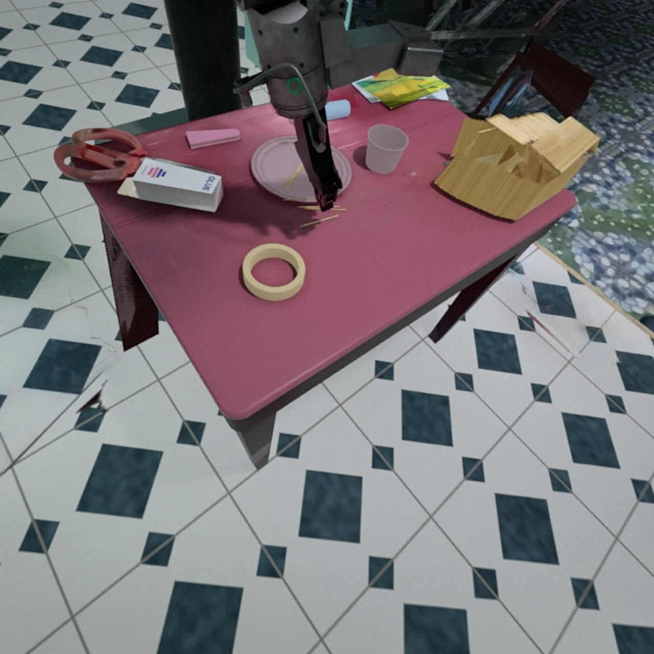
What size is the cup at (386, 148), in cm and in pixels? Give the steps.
Physical size ≈ 7.5 cm
Edges: (385, 174), (388, 125)
Size in pixels = √((388 - 385)² + (174 - 125)²) = 49 px
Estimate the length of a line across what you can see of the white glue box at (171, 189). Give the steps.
Physical size ≈ 5.1 cm
Edges: (168, 203), (177, 166)
Size in pixels = √((177 - 168)² + (203 - 166)²) = 38 px
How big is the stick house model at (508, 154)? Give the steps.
Physical size ≈ 18.9 cm
Edges: (459, 131), (567, 182)
Size in pixels = √((567 - 459)² + (182 - 131)²) = 119 px
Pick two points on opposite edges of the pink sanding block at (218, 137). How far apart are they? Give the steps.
Physical size ≈ 8.0 cm
Edges: (188, 140), (240, 136)
Size in pixels = √((240 - 188)² + (140 - 136)²) = 52 px
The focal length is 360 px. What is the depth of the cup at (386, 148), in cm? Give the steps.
Depth = focal length × physical size / size in pixels = 360 × 7.5 / 49 = 55.1 cm
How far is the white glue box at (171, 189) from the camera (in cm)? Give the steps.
Depth = focal length × physical size / size in pixels = 360 × 5.1 / 38 = 48.3 cm
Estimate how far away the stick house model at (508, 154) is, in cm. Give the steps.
Depth = focal length × physical size / size in pixels = 360 × 18.9 / 119 = 57.2 cm
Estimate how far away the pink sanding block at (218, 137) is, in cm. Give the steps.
Depth = focal length × physical size / size in pixels = 360 × 8.0 / 52 = 55.4 cm
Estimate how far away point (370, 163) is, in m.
0.579
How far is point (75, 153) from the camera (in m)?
0.501
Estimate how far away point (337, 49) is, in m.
0.311
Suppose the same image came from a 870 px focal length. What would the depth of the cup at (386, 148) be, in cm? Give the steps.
Depth = focal length × physical size / size in pixels = 870 × 7.5 / 49 = 133.2 cm
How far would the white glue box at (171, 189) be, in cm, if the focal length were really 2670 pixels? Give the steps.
Depth = focal length × physical size / size in pixels = 2670 × 5.1 / 38 = 358.3 cm
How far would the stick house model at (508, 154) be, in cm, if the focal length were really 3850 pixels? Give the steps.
Depth = focal length × physical size / size in pixels = 3850 × 18.9 / 119 = 611.5 cm
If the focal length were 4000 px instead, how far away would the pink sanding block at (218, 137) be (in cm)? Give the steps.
Depth = focal length × physical size / size in pixels = 4000 × 8.0 / 52 = 615.4 cm
